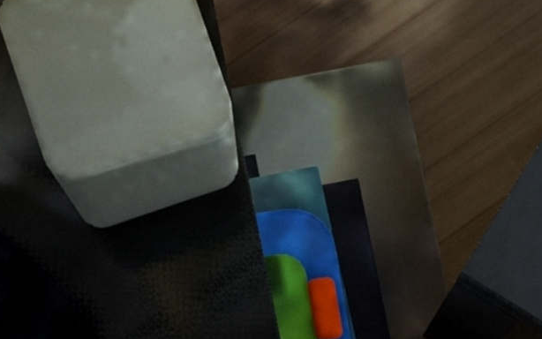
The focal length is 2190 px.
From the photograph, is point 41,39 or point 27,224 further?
point 27,224

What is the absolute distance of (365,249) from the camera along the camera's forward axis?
174.9cm

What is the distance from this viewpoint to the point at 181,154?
1134mm

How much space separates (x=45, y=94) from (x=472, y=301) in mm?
462

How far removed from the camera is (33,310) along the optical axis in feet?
4.23

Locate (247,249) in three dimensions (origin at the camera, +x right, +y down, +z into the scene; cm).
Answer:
(-1.4, 4.7, 129.5)

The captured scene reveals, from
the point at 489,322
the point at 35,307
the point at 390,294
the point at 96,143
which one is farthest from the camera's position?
the point at 390,294

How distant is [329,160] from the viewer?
1.85 m

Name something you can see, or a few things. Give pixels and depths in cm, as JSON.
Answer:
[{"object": "whitish-grey rectangular block", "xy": [139, 79], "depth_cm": 110.4}]

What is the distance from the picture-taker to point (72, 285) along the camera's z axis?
1.29 m

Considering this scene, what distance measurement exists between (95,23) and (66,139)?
6.1 cm

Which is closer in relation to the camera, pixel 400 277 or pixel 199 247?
pixel 199 247

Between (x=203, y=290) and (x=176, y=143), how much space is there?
20.9cm

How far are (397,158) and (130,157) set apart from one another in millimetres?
775

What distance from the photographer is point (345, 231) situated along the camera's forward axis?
1752mm

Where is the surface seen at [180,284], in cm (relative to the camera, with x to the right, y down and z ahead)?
(-5.3, 6.8, 129.2)

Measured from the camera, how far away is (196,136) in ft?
3.61

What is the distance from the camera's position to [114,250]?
1.30 metres
